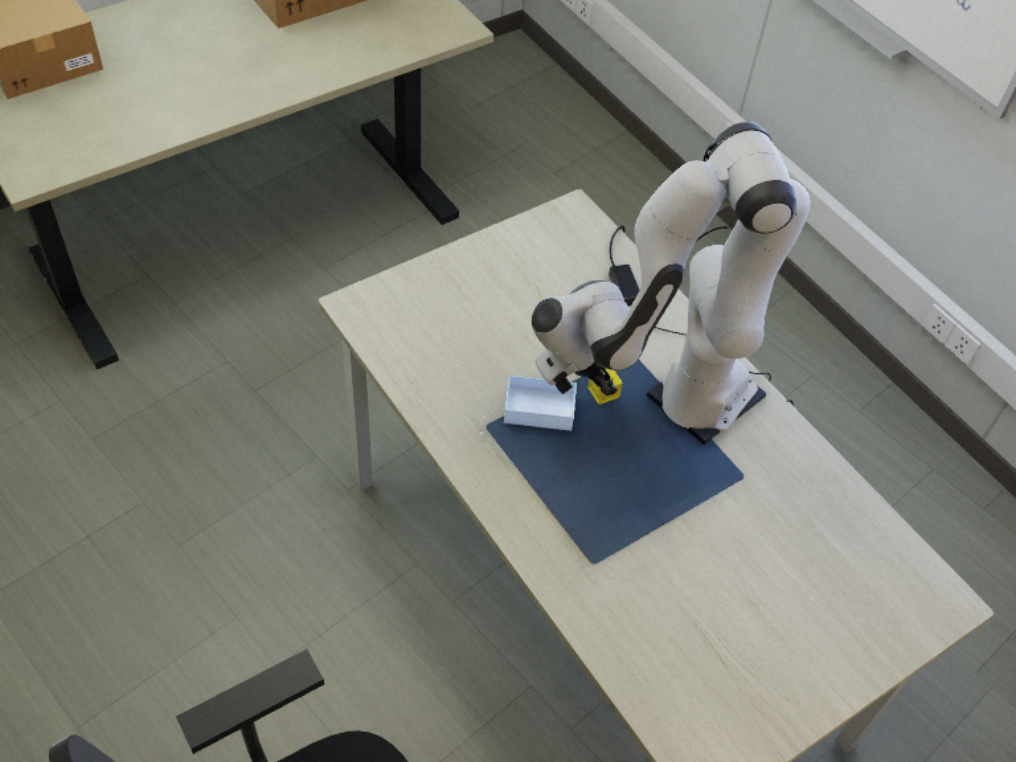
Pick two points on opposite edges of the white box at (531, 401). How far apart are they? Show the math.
Real size ≈ 14.7 cm
Edges: (506, 399), (574, 406)
Size in pixels = sqrt((574 - 506)^2 + (406 - 399)^2) = 68 px
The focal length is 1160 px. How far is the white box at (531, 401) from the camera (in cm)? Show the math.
Depth = focal length * real size / size in pixels = 1160 * 14.7 / 68 = 250.8 cm
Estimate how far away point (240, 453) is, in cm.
327.1
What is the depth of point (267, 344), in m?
3.520
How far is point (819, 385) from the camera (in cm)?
354.9
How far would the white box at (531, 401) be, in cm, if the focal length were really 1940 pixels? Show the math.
Depth = focal length * real size / size in pixels = 1940 * 14.7 / 68 = 419.4 cm
